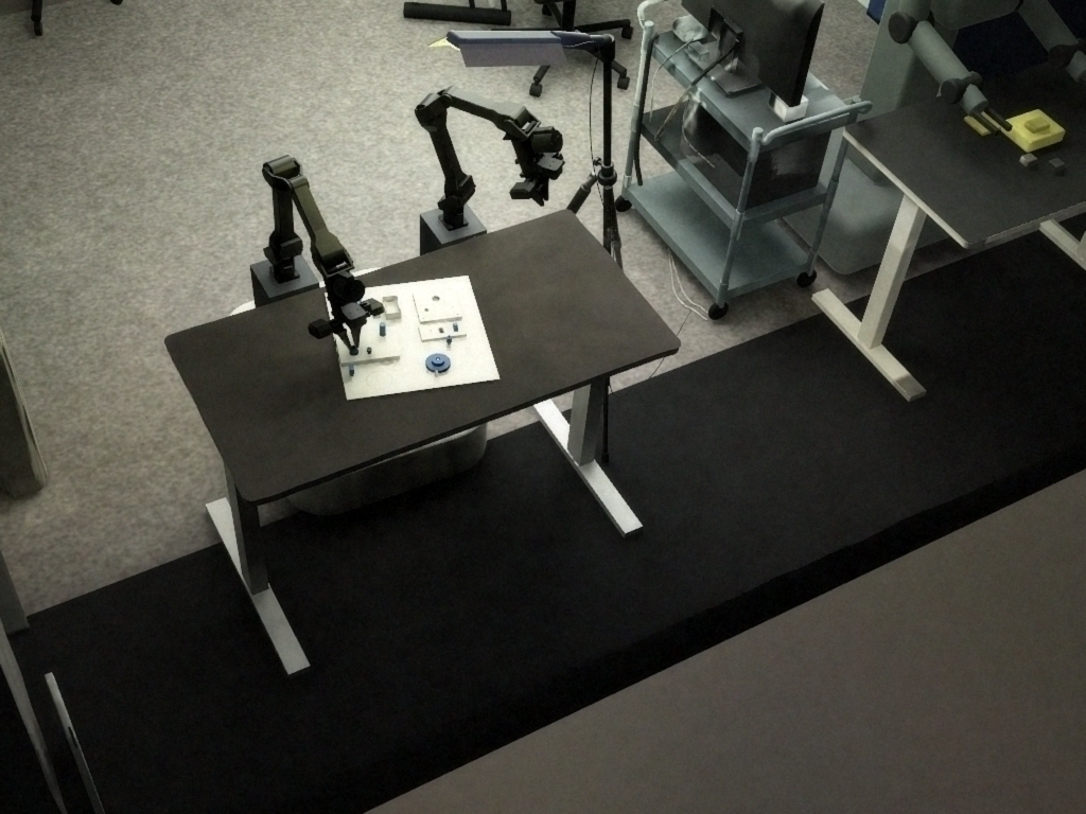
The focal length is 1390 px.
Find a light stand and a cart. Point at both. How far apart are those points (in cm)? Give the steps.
Light stand: at (530, 43), depth ≈ 322.4 cm
Cart: at (722, 207), depth ≈ 450.3 cm
Offset in the image plane ≈ 64.2 cm
Depth offset = 450.3 - 322.4 = 127.9 cm
Distance = √(offset in the image plane² + depth offset²) = √(64.2² + 127.9²) = 143.1 cm
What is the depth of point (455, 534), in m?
4.09
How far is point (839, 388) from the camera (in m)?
4.59
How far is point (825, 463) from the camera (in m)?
4.37
